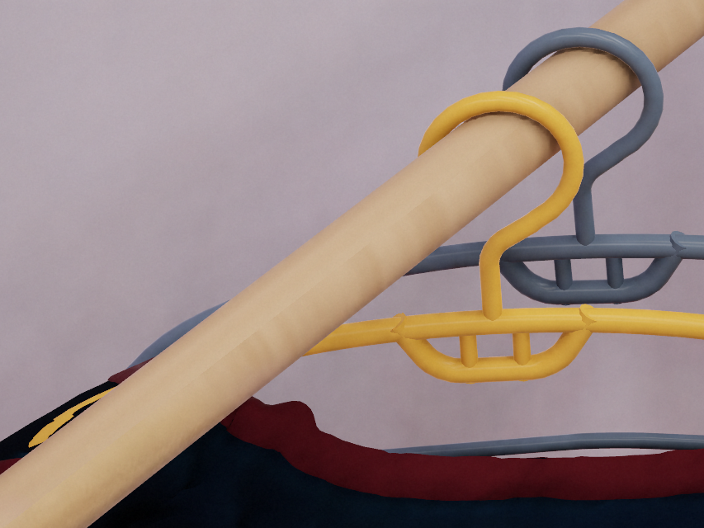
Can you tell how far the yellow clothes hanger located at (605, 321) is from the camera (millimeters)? 1026 millimeters.
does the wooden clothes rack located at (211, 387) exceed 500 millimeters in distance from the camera Yes.
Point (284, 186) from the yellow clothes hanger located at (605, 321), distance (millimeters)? 237 millimeters.
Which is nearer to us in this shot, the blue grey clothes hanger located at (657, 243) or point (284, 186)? The blue grey clothes hanger located at (657, 243).
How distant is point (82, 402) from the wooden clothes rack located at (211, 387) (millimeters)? 180 millimeters.
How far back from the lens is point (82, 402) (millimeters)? 1058 millimeters.
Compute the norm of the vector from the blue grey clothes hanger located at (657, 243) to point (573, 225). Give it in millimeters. 283 millimeters.
